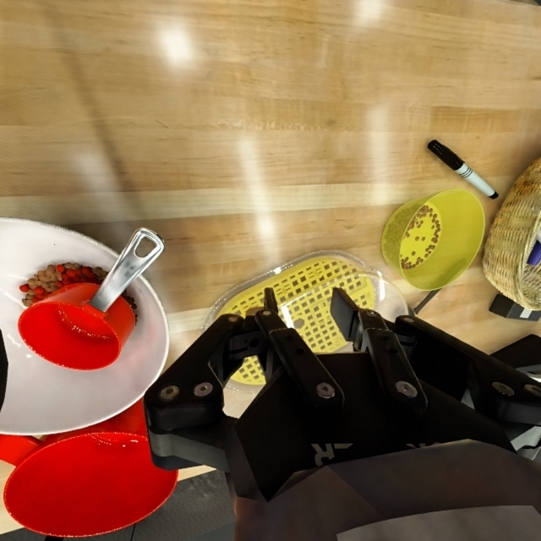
- Estimate depth: the white marker at (476, 183).
- roughly 293 millimeters
- What is the distance between the camera and the spot at (488, 281)?
- roughly 373 millimeters
- So how far is the red measuring cup at (91, 338) from the yellow bowl at (453, 215)?
- roughly 437 millimeters
- From the camera's point of view, is the red measuring cup at (91, 338) or the spot at (146, 483) farther away?
- the spot at (146, 483)
- The yellow bowl at (453, 215) is how far from the camera?
- roughly 289 millimeters
- Camera distance of the spot at (116, 461)?
- roughly 275 millimeters
- What's the range from the camera to the spot at (108, 338)?
- roughly 222 millimeters
